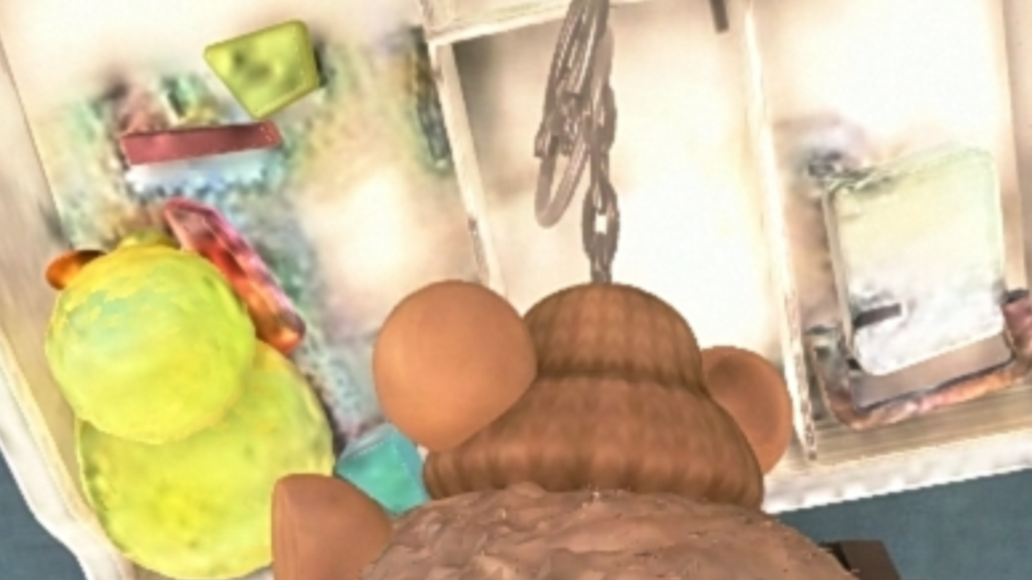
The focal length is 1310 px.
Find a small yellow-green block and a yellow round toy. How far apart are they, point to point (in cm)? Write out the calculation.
Small yellow-green block: pixel (264, 83), depth: about 25.9 cm
Yellow round toy: pixel (211, 421), depth: about 24.6 cm
Gap in the image plane: about 6.7 cm
Depth gap = 25.9 - 24.6 = 1.3 cm
Total distance = sqrt(gap in the image plane^2 + depth gap^2) = sqrt(6.7^2 + 1.3^2) = 6.8 cm
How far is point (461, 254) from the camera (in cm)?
27.7
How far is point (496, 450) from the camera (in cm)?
13.2
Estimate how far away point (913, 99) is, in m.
0.266
